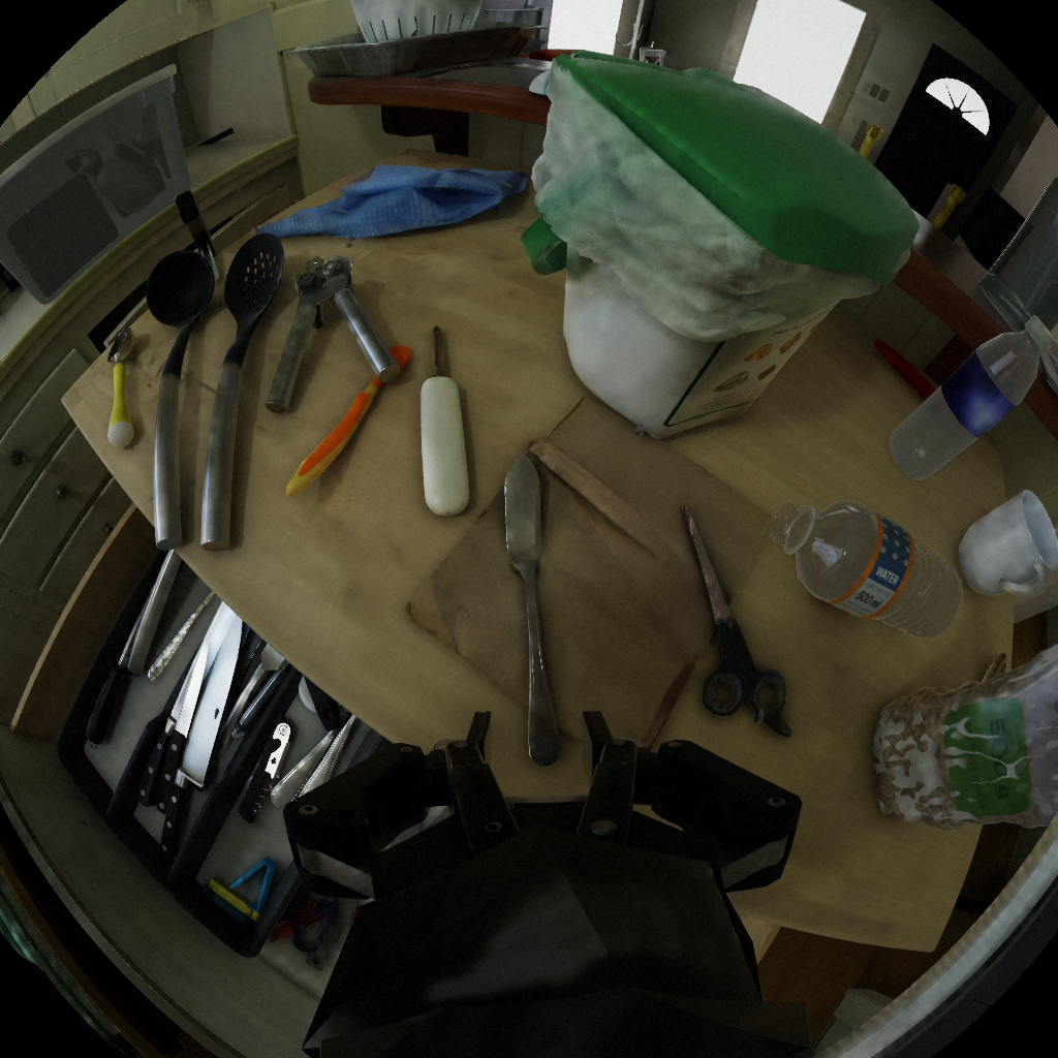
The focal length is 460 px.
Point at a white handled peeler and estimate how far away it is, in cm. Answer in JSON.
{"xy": [438, 450], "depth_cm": 29.2}
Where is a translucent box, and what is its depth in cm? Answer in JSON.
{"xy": [159, 164], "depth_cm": 42.4}
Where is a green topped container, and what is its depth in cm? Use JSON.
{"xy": [687, 162], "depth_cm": 13.1}
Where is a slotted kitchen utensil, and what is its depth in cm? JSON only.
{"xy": [222, 411], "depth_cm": 28.3}
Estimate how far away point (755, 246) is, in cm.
14.1
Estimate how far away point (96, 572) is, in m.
0.343
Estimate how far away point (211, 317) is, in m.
0.366
